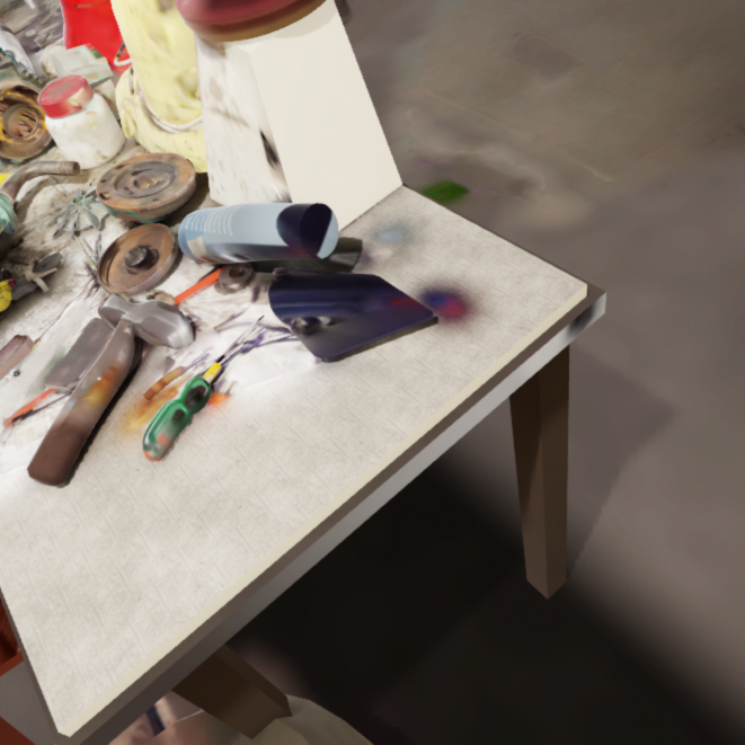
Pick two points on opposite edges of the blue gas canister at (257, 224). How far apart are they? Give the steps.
Physical size: about 5.7 cm
Opposite edges: (256, 203), (259, 260)
Size in the image = sqrt((259 - 256)^2 + (260 - 203)^2) = 57 px
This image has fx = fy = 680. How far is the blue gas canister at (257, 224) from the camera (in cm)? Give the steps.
Depth = focal length * physical size / size in the image = 680 * 5.7 / 57 = 68.0 cm
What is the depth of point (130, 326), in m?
0.718
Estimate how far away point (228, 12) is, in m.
0.627
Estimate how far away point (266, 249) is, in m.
0.675
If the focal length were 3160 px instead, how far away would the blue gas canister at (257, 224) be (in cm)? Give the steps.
Depth = focal length * physical size / size in the image = 3160 * 5.7 / 57 = 316.0 cm
